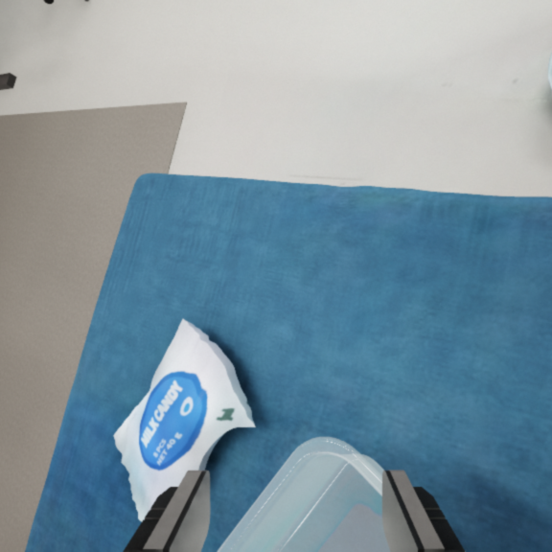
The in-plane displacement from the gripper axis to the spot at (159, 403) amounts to 9.6 cm to the left and 1.5 cm down.
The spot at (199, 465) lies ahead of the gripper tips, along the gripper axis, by 10.5 cm.
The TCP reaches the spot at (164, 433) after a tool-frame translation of 9.0 cm to the left, 3.2 cm down and 11.6 cm forward.
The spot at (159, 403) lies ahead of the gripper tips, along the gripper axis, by 12.3 cm.
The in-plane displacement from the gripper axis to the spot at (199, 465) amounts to 6.4 cm to the left and 4.8 cm down.
